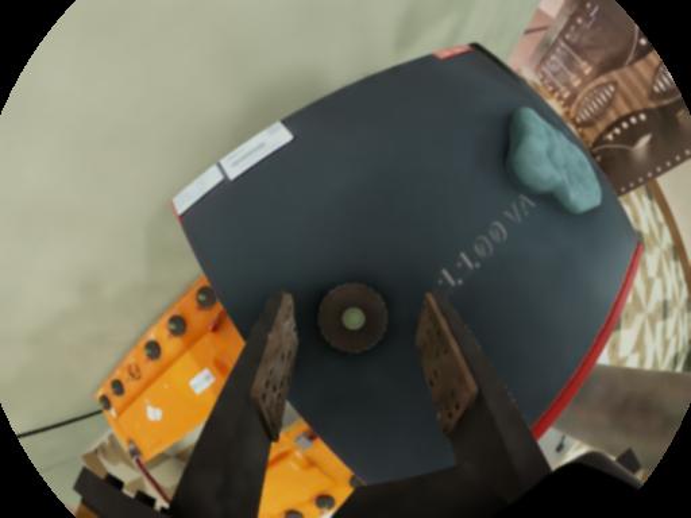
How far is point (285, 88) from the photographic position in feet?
0.67

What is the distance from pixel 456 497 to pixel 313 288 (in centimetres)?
12.9

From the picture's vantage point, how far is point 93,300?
201 millimetres

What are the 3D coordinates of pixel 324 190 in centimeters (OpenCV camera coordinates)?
(-1.2, -4.0, 14.8)

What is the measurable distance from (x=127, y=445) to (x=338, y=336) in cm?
61.0

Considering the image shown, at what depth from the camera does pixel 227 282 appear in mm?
138

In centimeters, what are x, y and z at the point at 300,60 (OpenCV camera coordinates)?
(-4.1, -18.2, 18.4)

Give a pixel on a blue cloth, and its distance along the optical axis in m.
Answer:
(544,173), 0.125 m

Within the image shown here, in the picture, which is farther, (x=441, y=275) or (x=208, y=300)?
(x=208, y=300)

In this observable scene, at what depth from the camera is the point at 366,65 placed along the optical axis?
243 mm

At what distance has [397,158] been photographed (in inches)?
6.00

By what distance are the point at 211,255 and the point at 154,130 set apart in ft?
0.38

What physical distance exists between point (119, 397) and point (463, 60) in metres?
0.75

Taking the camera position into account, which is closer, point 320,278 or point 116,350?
point 320,278

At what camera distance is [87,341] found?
0.746 feet

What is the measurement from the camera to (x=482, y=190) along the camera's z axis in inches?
5.86

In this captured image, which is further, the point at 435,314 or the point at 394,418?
the point at 394,418

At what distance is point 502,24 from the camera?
11.64 inches
